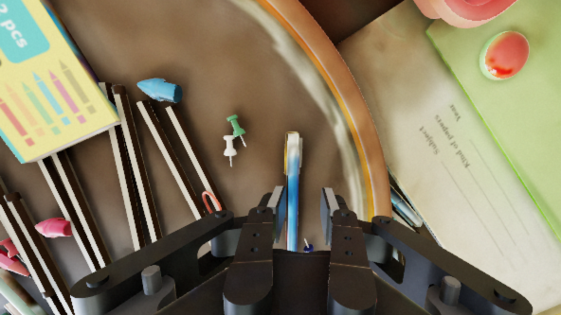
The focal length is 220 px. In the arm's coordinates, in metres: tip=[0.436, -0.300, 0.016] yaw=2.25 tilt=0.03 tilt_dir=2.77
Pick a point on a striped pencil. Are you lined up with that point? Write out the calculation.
Striped pencil: pixel (18, 208)
Where the gripper would land: (302, 193)
Offset right in the image ≈ -0.207 m
Offset up in the image ≈ -0.015 m
Image right, in the arm's axes = (cos(yaw), sin(yaw)) = (cos(2.25), sin(2.25)) = (-0.628, 0.778)
Image up, in the arm's axes = (-sin(yaw), cos(yaw)) = (-0.778, -0.628)
Move = offset right * image right + offset up * image up = -0.207 * (-0.628, 0.778) + (-0.015) * (-0.778, -0.628) = (0.142, -0.152) m
New position = tip + move = (0.436, -0.300) + (0.142, -0.152) = (0.578, -0.452) m
Distance to move = sqrt(0.142^2 + (-0.152)^2) = 0.208 m
Lined up (within 0.02 m)? 0.208 >= 0.02, so no
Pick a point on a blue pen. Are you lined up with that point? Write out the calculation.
Blue pen: pixel (290, 243)
Where the gripper would land: (302, 193)
Offset right in the image ≈ -0.008 m
Offset up in the image ≈ -0.036 m
Image right, in the arm's axes = (cos(yaw), sin(yaw)) = (cos(2.25), sin(2.25)) = (-0.628, 0.778)
Image up, in the arm's axes = (-sin(yaw), cos(yaw)) = (-0.778, -0.628)
Move = offset right * image right + offset up * image up = -0.008 * (-0.628, 0.778) + (-0.036) * (-0.778, -0.628) = (0.033, 0.016) m
New position = tip + move = (0.436, -0.300) + (0.033, 0.016) = (0.469, -0.284) m
Distance to move = sqrt(0.033^2 + 0.016^2) = 0.037 m
Lined up (within 0.02 m)? 0.037 >= 0.02, so no
